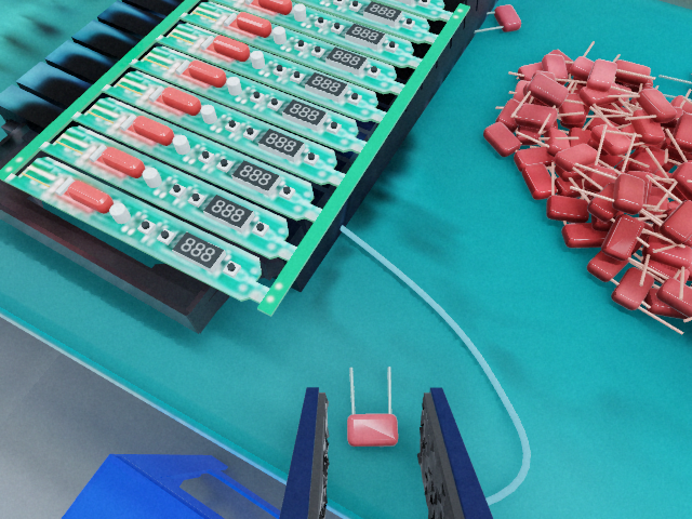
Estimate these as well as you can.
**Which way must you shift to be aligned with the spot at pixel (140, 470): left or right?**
Left.

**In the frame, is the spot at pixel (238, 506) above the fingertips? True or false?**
False.

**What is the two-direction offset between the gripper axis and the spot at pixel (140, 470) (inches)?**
Left: 7.5 inches / down: 9.0 inches.

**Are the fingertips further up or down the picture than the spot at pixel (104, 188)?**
Down.

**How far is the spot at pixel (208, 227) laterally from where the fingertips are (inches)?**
Left: 2.1 inches.

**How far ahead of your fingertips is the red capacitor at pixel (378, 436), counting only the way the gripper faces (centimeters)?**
Around 0.6 centimeters.

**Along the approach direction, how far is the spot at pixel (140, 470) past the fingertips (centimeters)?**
Around 23.4 centimeters.

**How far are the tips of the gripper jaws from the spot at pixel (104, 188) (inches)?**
Around 4.8 inches.

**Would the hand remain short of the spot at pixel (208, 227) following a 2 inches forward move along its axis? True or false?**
False.

